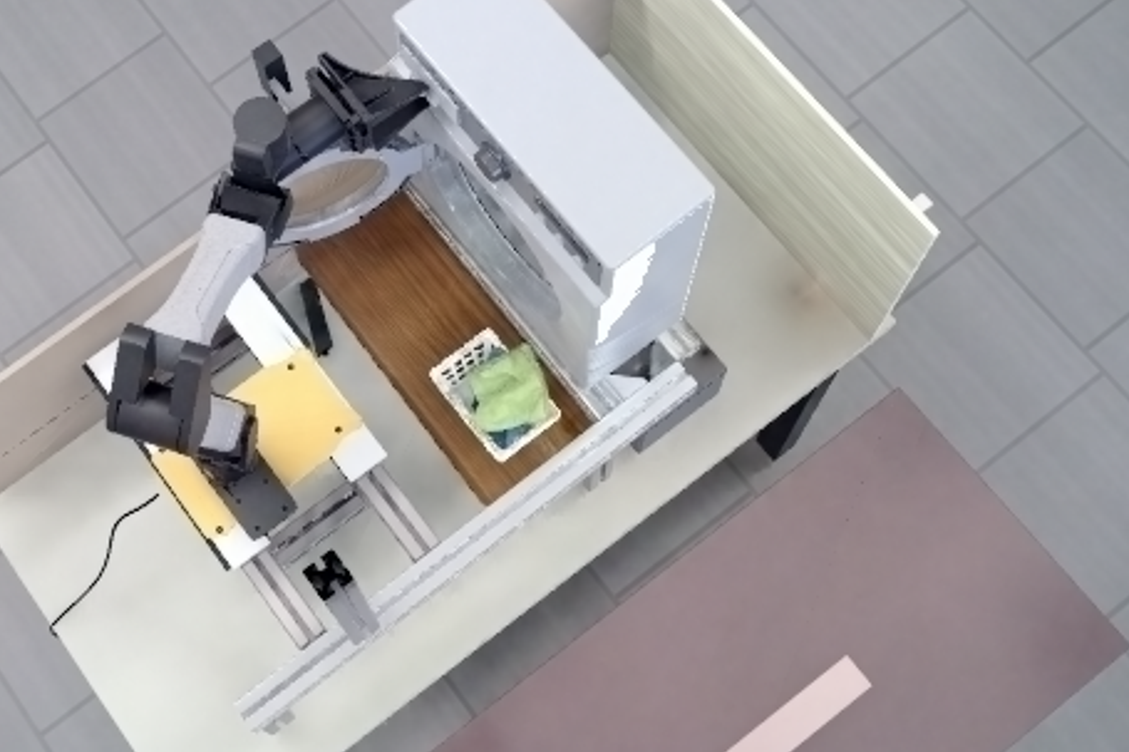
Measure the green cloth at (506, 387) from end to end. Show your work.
Physical span ≈ 8.8 cm
Edges: (500, 357), (515, 426)
Span in the image = sqrt((515 - 500)^2 + (426 - 357)^2) = 71 px
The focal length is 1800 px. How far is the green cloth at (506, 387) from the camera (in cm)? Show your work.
Distance = focal length * physical span / span in the image = 1800 * 8.8 / 71 = 223.1 cm
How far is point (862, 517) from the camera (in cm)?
233.0
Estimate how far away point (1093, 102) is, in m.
3.279
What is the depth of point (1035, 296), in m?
3.164
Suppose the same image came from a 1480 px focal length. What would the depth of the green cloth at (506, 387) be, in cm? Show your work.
Distance = focal length * physical span / span in the image = 1480 * 8.8 / 71 = 183.4 cm
